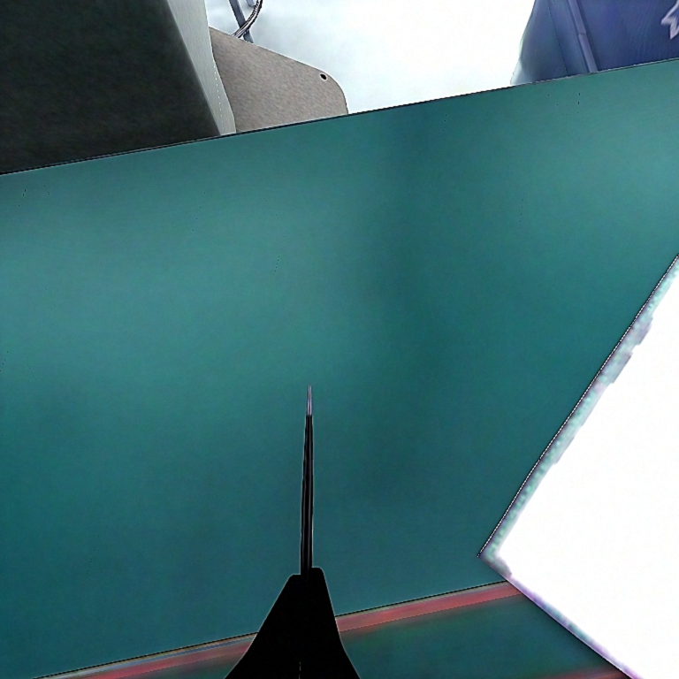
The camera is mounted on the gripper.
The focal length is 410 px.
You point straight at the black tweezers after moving 0.0 inches to the right and 1.0 inches up.
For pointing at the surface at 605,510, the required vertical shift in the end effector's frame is down.
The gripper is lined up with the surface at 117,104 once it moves 4.6 inches to the left and 6.4 inches up.
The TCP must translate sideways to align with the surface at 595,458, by 4.8 inches to the right.
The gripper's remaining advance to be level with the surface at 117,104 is 6.6 inches.
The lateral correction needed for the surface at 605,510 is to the right.
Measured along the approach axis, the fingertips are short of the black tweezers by 0.3 inches.
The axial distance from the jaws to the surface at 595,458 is 2.6 inches.
